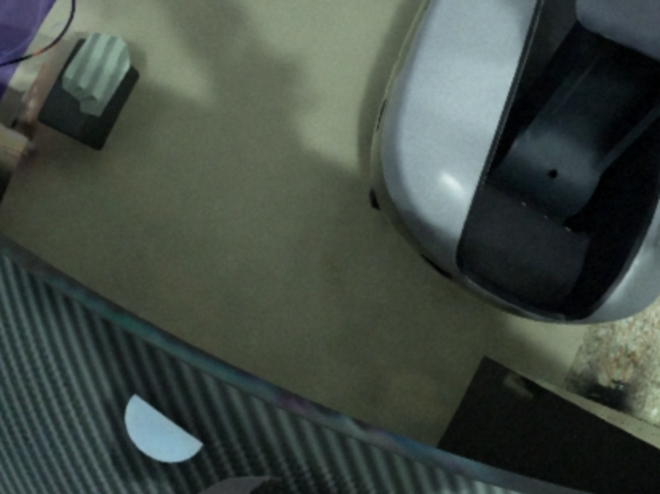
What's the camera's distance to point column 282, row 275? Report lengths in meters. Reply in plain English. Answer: From where the picture was taken, point column 282, row 275 is about 0.907 m away.
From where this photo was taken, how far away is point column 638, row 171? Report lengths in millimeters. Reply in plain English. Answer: From where the picture was taken, point column 638, row 171 is about 625 mm away.
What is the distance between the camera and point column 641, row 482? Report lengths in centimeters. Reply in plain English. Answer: The depth of point column 641, row 482 is 37.0 cm.
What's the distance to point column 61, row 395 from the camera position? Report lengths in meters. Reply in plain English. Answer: The z-distance from the camera to point column 61, row 395 is 0.104 m.
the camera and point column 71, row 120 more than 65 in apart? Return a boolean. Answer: false
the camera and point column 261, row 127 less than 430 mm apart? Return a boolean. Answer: false
